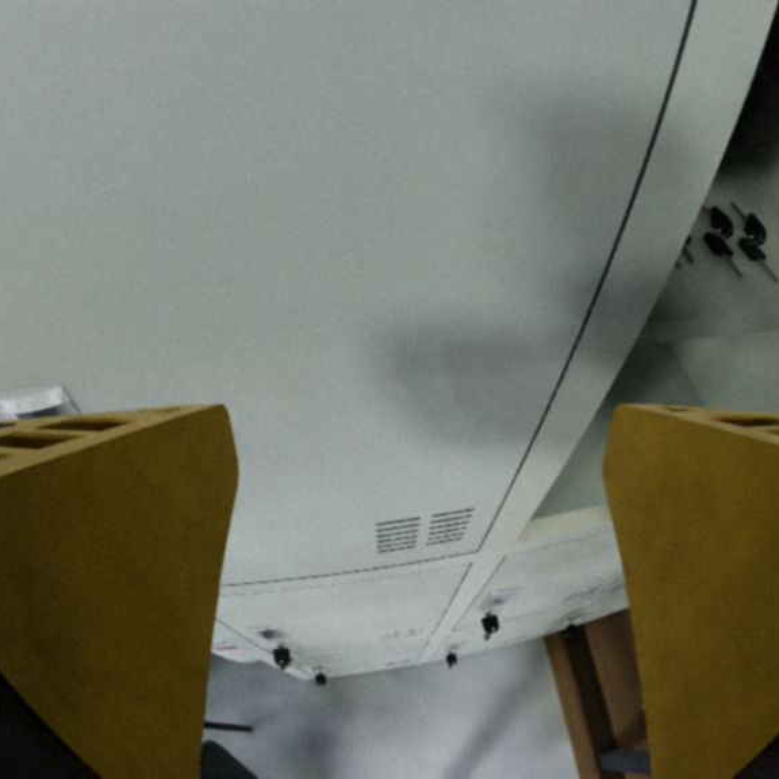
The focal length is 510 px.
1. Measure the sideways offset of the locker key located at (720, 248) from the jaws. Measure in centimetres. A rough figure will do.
24 centimetres right.
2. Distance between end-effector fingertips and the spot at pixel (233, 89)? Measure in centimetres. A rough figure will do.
9 centimetres.
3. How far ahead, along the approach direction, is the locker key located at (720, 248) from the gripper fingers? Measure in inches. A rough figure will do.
11 inches.
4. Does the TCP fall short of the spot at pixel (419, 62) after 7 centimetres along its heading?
No.
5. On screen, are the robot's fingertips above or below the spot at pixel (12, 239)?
Below.
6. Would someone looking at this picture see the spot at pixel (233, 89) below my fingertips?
No.
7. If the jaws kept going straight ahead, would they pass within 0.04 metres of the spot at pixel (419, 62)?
No.
